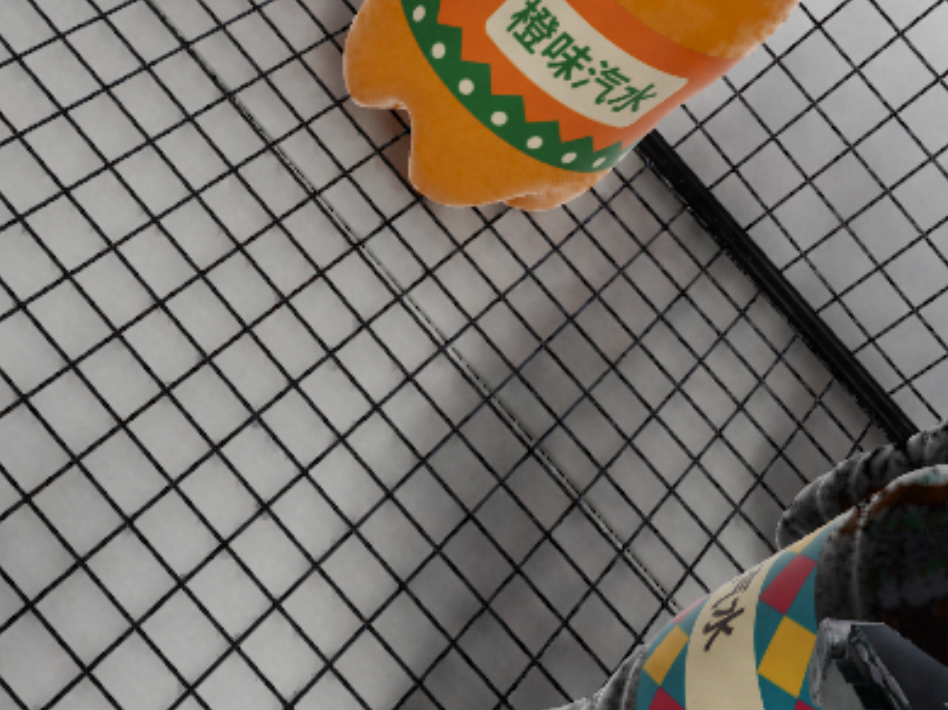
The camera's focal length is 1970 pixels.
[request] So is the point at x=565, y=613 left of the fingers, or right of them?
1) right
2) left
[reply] 1
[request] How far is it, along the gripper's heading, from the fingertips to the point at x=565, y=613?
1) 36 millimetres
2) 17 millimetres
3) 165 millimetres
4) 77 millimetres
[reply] 3
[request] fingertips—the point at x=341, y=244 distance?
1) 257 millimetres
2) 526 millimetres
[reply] 1
